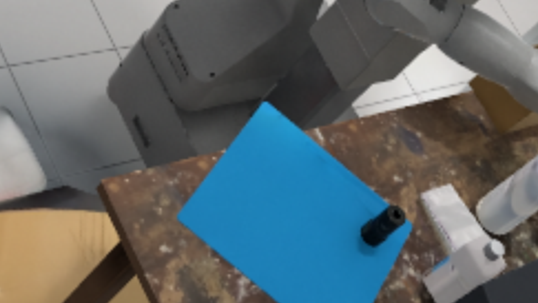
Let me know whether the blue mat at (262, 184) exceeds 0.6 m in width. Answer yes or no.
no
